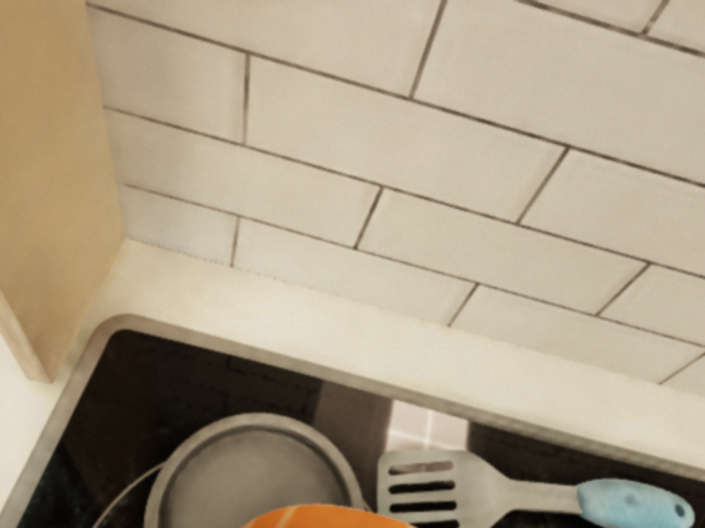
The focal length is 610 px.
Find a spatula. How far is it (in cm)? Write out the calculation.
Location: (610, 502)
Edges: (377, 497), (681, 497)
Span in pixels = 681 - 377 = 304 px
Physical span: about 11.9 cm
Distance from the camera = focal length * physical span / span in pixels = 610 * 11.9 / 304 = 23.9 cm
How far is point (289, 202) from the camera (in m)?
0.229
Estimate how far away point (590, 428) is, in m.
0.259
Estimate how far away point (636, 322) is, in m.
0.244
